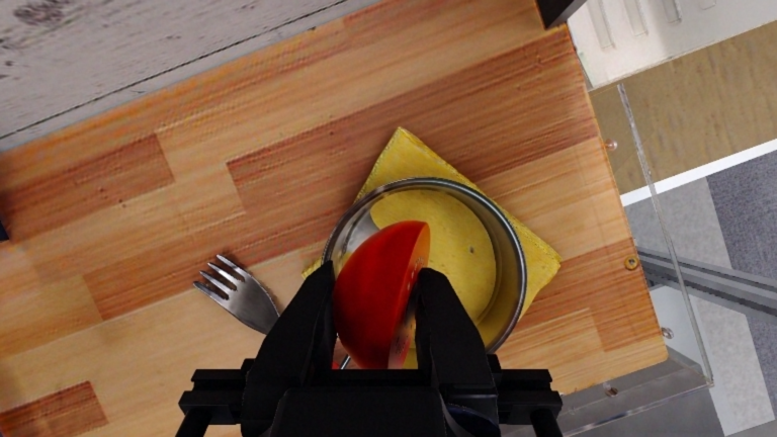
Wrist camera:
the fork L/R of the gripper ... Left
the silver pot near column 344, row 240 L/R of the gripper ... Left
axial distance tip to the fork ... 4.5cm
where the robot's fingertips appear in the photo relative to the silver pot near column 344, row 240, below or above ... Below
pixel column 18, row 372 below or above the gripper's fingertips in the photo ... Below
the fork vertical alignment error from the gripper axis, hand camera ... Down 5.2cm
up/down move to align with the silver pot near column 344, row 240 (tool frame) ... Down 1.4cm
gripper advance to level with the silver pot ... 5.7cm
